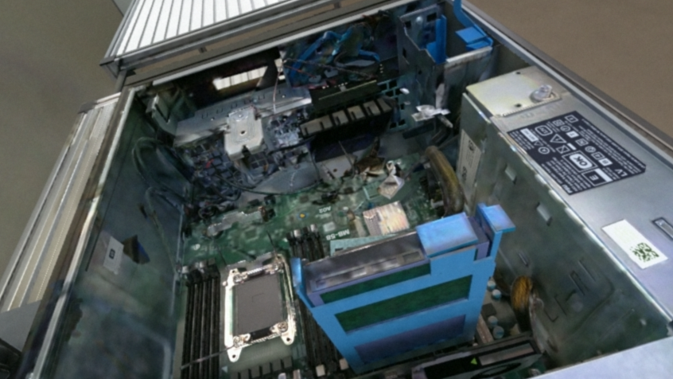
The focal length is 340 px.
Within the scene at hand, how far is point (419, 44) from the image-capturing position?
443mm

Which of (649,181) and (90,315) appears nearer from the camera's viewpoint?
(649,181)

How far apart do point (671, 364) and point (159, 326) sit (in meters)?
0.382

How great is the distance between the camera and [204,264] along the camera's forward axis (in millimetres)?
389

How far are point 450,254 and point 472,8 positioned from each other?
722 millimetres

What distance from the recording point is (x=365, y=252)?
7.21 inches

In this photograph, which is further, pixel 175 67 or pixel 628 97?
pixel 628 97

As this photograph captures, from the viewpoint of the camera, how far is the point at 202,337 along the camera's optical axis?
1.130 feet

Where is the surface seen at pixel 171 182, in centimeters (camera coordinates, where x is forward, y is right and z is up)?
(46.4, -22.7, 0.9)

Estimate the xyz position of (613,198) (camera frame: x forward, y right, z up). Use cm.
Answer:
(19.7, 15.9, -0.5)

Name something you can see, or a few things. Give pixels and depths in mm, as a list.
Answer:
- hard drive [352,293]: 182 mm

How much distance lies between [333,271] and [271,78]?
365 mm

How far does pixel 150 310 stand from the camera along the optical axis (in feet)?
1.105

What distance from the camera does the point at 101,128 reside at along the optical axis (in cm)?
72.5

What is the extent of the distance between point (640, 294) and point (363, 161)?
31.5cm

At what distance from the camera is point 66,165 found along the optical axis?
0.660 metres

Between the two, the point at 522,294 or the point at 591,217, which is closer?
the point at 591,217

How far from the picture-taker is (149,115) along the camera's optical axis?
462 mm
